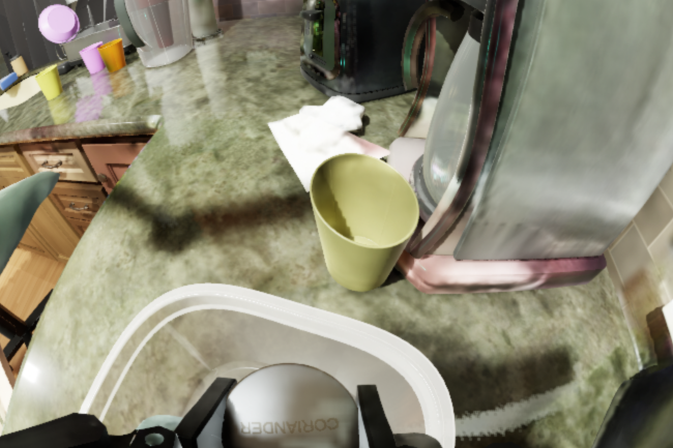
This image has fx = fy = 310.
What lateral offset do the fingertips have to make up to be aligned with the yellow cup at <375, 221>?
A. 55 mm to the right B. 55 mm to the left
A

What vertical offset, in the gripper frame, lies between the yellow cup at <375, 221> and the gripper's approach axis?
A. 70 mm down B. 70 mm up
B

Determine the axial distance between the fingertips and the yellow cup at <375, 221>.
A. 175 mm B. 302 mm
A

